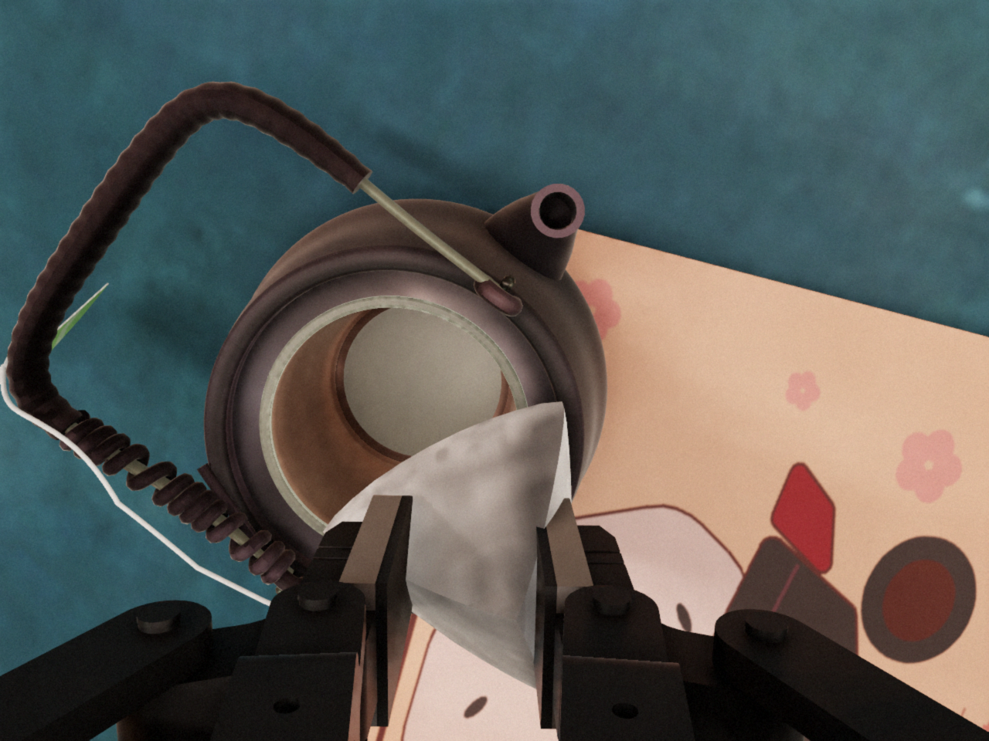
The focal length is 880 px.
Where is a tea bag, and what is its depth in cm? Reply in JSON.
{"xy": [465, 597], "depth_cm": 13.9}
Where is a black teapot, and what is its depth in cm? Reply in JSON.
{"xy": [535, 298], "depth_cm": 18.3}
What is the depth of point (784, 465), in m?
0.251
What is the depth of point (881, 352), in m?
0.244
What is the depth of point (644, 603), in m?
0.114
